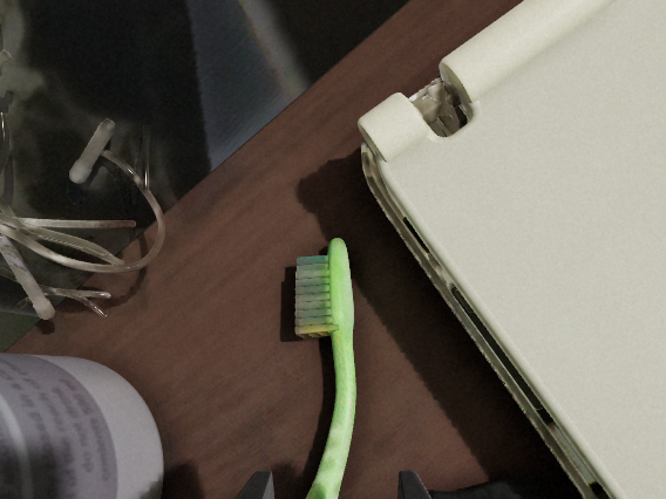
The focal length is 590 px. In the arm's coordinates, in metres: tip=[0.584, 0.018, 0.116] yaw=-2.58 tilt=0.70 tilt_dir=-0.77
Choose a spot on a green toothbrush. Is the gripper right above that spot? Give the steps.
Green toothbrush: at (315, 310)
Where the gripper would land: (380, 457)
Error right in the picture ≈ -0.017 m
Error up in the picture ≈ 0.042 m
Picture right, in the arm's axes = (cos(yaw), sin(yaw)) = (cos(-2.58), sin(-2.58)) = (-0.846, -0.533)
Picture up, in the arm's axes = (-sin(yaw), cos(yaw)) = (0.533, -0.846)
Move = error right × picture right + error up × picture up = -0.017 × (-0.846, -0.533) + 0.042 × (0.533, -0.846) = (0.037, -0.026) m
Target = tip + move = (0.584, 0.018) + (0.037, -0.026) = (0.621, -0.008) m
Length of the move = √(0.037² + (-0.026)²) = 0.045 m
Lined up (within 0.02 m)? 0.045 ≥ 0.02, so no
